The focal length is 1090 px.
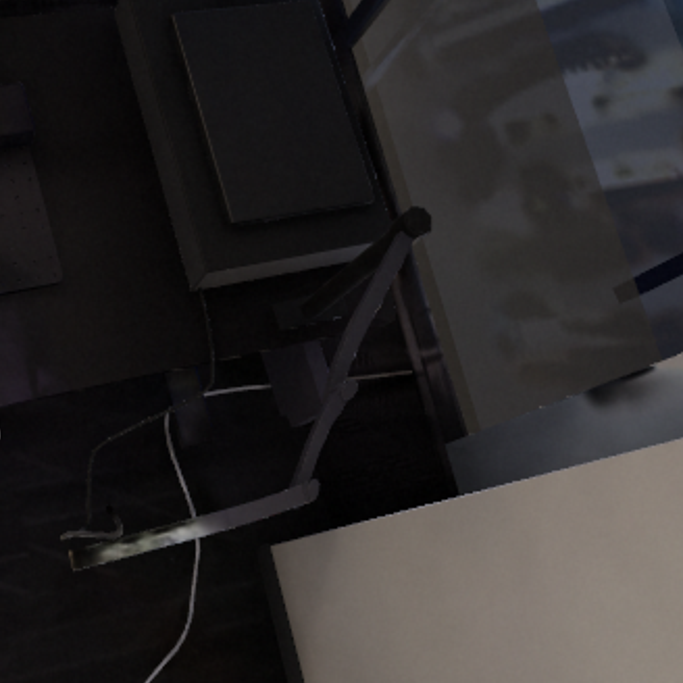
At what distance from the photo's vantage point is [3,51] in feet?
5.317

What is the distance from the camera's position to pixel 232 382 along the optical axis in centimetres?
257.5

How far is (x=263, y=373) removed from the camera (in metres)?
2.611

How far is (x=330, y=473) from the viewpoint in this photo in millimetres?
2609

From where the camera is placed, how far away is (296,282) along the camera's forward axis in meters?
1.705

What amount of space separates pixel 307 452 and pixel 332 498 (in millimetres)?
1426

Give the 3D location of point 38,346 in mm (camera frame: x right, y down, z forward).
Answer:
(-429, 8, 1520)

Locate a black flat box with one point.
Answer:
(284, 167)

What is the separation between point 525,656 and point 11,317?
0.854 metres

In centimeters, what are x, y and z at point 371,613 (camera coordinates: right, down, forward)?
(5.1, 48.1, 198.1)

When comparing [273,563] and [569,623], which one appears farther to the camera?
[273,563]

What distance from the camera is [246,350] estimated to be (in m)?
1.641

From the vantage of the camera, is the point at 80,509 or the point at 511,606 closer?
the point at 511,606

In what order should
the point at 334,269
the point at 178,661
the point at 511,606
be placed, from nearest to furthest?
the point at 511,606, the point at 334,269, the point at 178,661

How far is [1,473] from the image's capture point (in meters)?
2.316

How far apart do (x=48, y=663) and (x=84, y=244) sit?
1.076m

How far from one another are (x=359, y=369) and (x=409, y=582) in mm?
944

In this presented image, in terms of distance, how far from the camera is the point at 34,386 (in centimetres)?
150.2
